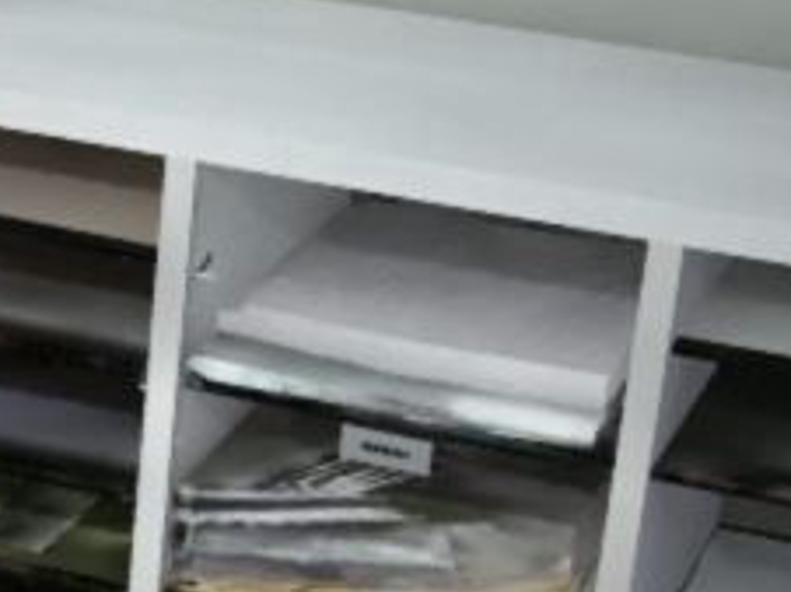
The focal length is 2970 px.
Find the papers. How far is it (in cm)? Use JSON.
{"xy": [225, 359], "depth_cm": 154.7}
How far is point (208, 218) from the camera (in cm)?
153.5
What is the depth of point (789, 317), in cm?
150.0
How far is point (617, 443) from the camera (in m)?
1.509
